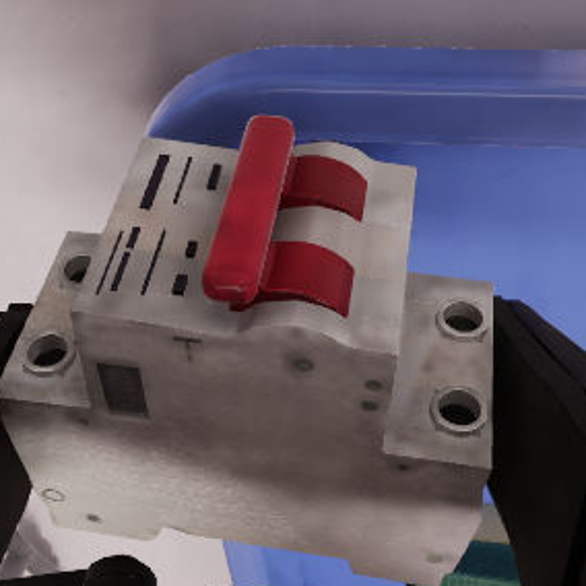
Jaw opening for the white circuit breaker at (277, 318) in centimetres? Tell me briefly.
Something like 7.5 centimeters.
What distance separates the white circuit breaker at (277, 318) from the camera in centimetres? Tell me briefly.
The depth is 11.3 centimeters.
